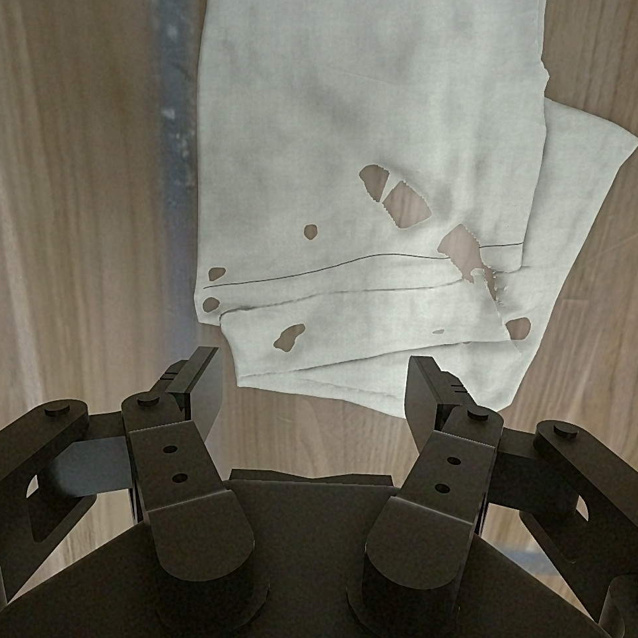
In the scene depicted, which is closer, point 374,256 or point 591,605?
point 591,605

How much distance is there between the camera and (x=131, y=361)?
0.290 m

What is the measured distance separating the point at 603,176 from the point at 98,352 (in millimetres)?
303

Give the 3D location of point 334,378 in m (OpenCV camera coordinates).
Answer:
(0.010, 0.036, 0.285)

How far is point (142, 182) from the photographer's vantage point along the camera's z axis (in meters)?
0.254

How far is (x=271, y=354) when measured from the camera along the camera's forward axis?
0.285m

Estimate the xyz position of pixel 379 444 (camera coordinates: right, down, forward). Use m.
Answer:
(0.040, 0.083, 0.305)

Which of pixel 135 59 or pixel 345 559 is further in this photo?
pixel 135 59

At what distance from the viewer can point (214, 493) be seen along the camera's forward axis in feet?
0.237

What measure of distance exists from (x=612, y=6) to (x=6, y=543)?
1.001ft

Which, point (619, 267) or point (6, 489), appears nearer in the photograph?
point (6, 489)

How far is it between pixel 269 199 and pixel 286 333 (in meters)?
0.080

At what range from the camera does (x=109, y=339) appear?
28.5cm

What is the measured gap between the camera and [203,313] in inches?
10.90

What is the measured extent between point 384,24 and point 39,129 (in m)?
0.185

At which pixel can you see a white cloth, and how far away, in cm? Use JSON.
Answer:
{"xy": [432, 111], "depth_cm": 22.8}

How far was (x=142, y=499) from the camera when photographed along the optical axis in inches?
2.85

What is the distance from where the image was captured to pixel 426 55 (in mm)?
218
